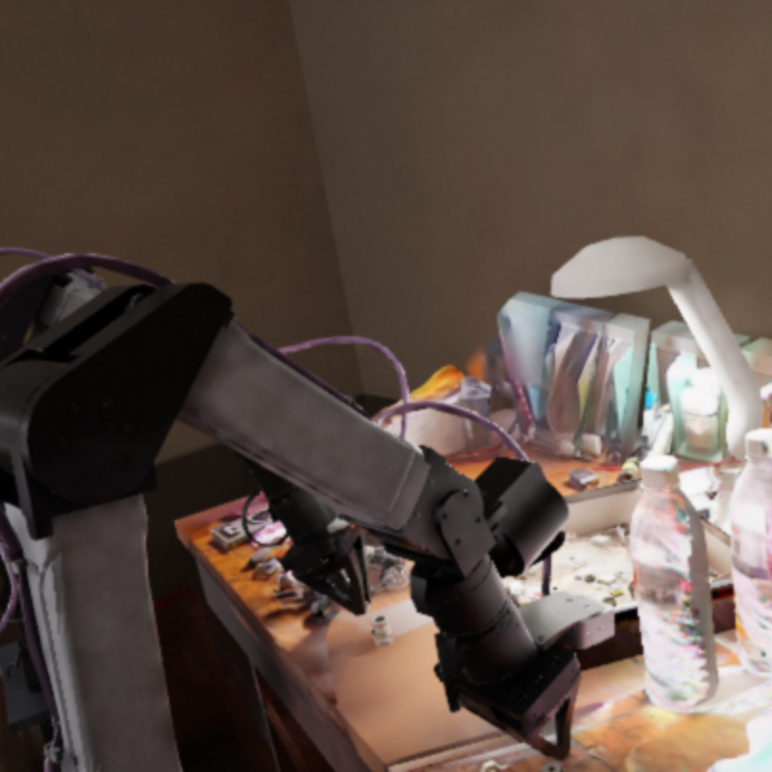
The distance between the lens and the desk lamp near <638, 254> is 893 mm.
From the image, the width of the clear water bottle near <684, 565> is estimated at 60 mm.
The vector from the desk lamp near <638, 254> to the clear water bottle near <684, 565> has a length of 312 mm.
